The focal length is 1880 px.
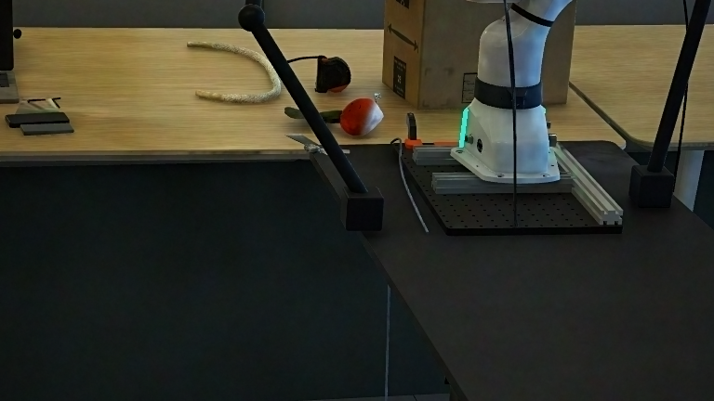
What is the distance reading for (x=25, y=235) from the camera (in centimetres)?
457.5

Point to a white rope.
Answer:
(228, 97)

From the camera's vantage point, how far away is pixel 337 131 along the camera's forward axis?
3635mm

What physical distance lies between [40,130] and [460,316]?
1126 millimetres

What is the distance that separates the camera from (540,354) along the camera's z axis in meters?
2.606

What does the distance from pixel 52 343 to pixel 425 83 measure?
1.408 m

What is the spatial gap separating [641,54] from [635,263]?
143.3 centimetres

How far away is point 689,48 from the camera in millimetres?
3150

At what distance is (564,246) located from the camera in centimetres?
301.9

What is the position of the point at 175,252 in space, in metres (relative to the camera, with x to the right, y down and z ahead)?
(-0.452, 0.128, 4.675)

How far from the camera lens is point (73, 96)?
3764 mm

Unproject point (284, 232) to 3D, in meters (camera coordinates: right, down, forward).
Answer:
(-0.181, 0.081, 4.722)

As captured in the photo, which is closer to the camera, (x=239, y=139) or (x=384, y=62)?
(x=239, y=139)

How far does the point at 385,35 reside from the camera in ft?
12.888

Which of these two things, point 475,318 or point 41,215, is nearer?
point 475,318

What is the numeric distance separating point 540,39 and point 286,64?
48.3 centimetres

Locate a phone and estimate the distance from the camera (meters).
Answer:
(22,118), 3.568 meters

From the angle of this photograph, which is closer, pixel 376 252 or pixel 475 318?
pixel 475 318

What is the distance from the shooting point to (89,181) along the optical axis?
4565 millimetres
